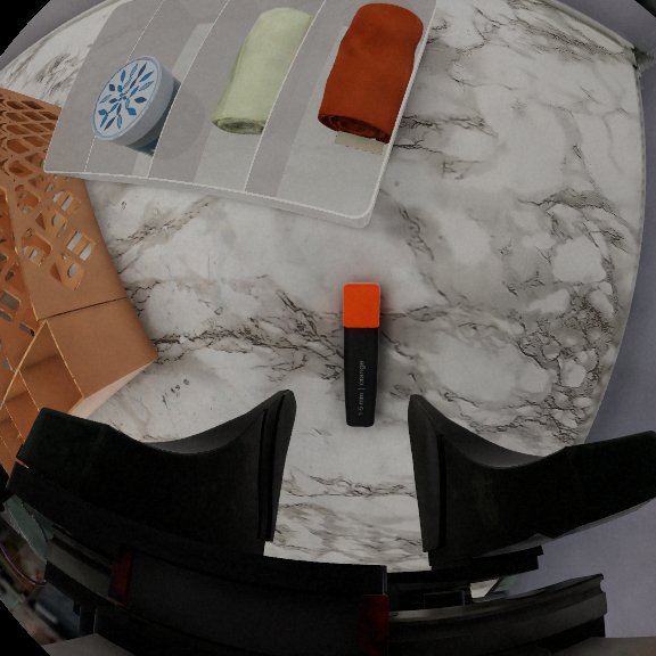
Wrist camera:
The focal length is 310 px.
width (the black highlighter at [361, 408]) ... 23 millimeters
